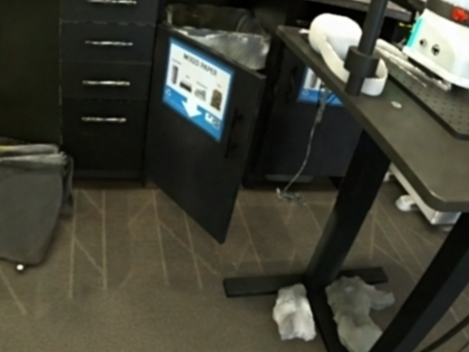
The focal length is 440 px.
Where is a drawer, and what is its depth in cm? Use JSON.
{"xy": [72, 80], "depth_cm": 143.9}
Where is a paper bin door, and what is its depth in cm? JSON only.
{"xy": [226, 94], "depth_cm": 119.3}
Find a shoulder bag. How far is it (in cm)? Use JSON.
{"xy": [8, 204], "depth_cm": 141.3}
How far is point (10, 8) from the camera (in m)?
1.25
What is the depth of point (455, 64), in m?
0.72
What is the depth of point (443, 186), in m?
0.48
